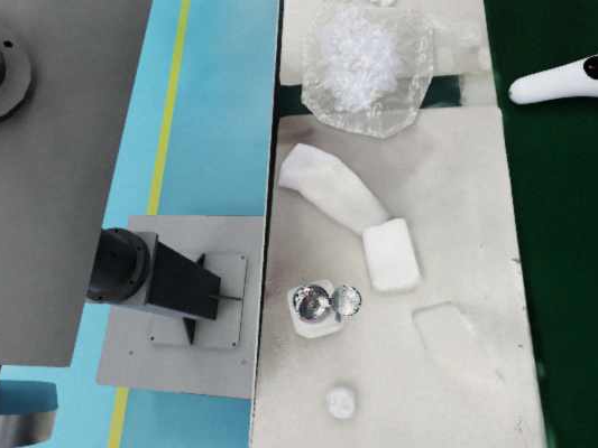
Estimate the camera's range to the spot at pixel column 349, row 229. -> 58.2 centimeters.
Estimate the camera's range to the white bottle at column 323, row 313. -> 43.5 centimeters.
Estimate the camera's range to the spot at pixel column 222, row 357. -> 101.6 centimeters.
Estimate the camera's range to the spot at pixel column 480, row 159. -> 59.2 centimeters.
